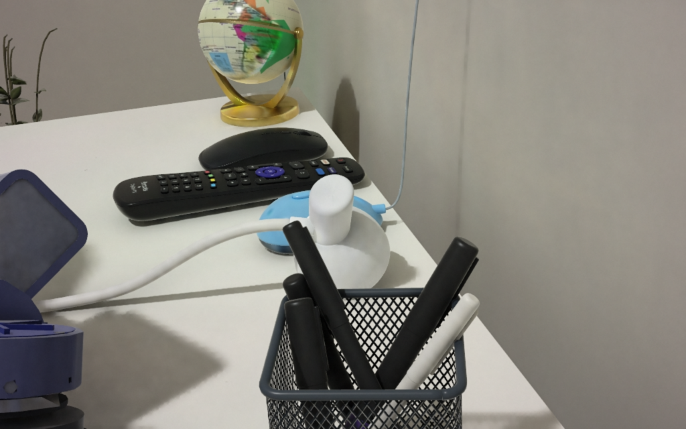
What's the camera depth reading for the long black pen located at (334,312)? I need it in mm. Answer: 369
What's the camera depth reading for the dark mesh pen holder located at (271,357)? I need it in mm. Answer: 340
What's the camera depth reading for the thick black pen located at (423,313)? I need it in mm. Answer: 368
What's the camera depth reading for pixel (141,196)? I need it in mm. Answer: 676
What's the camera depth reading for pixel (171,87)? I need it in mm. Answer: 2130
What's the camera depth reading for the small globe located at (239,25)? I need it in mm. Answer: 824
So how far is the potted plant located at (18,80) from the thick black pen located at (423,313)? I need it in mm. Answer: 931
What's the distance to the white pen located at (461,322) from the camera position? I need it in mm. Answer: 337
